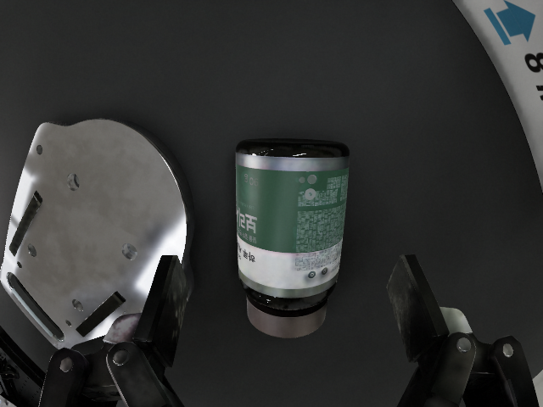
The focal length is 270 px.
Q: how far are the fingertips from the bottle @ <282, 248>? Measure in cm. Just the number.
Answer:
2.0
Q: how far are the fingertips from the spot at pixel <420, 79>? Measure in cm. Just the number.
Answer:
15.9
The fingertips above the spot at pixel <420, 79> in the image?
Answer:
no
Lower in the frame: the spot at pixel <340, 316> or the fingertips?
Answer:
the spot at pixel <340, 316>
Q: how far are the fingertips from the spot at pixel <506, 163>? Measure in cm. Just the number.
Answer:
21.9
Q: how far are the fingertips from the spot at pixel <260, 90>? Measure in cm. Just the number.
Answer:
11.3
